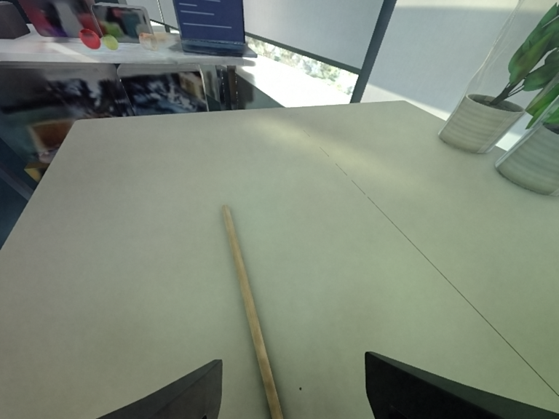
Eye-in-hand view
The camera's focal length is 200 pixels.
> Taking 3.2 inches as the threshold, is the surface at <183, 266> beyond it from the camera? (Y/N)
Y.
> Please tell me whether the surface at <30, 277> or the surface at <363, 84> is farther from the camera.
The surface at <363, 84> sits farther back.
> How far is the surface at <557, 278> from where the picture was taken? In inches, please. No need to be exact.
That's 8 inches.
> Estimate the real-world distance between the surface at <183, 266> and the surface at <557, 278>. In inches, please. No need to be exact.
It's about 16 inches.
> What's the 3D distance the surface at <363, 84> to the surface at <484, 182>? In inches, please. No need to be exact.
About 32 inches, straight-line.
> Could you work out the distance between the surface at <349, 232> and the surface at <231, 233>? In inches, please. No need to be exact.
Estimated: 5 inches.
